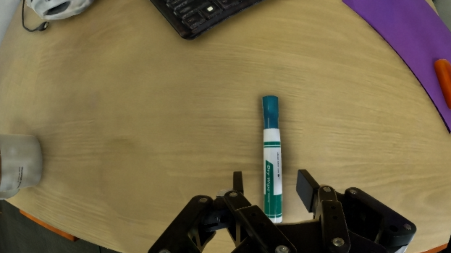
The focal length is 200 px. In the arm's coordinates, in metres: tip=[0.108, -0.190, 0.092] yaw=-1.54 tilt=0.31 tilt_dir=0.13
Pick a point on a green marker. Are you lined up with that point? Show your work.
Green marker: pixel (273, 153)
Spot straight below the gripper: (266, 176)
Gap right in the picture ≈ 0.007 m
Gap up in the picture ≈ 0.023 m
Picture right, in the arm's axes = (cos(yaw), sin(yaw)) = (cos(-1.54), sin(-1.54)) = (0.031, -1.000)
Picture up, in the arm's axes = (-sin(yaw), cos(yaw)) = (1.000, 0.031)
Move = gap right × picture right + gap up × picture up = 0.007 × (0.031, -1.000) + 0.023 × (1.000, 0.031) = (0.023, -0.006) m
Goal = tip + move = (0.108, -0.190) + (0.023, -0.006) = (0.131, -0.196) m
Length of the move = √(0.023² + (-0.006)²) = 0.024 m
Lined up (within 0.02 m)? 0.024 ≥ 0.02, so no
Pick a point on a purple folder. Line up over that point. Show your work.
Purple folder: pixel (373, 0)
Spot straight below the gripper: (266, 176)
Gap right in the picture ≈ 0.195 m
Gap up in the picture ≈ 0.265 m
Picture right, in the arm's axes = (cos(yaw), sin(yaw)) = (cos(-1.54), sin(-1.54)) = (0.031, -1.000)
Picture up, in the arm's axes = (-sin(yaw), cos(yaw)) = (1.000, 0.031)
Move = gap right × picture right + gap up × picture up = 0.195 × (0.031, -1.000) + 0.265 × (1.000, 0.031) = (0.271, -0.187) m
Goal = tip + move = (0.108, -0.190) + (0.271, -0.187) = (0.379, -0.377) m
Length of the move = √(0.271² + (-0.187)²) = 0.329 m
Lined up to begin with (within 0.02 m)? 0.329 ≥ 0.02, so no
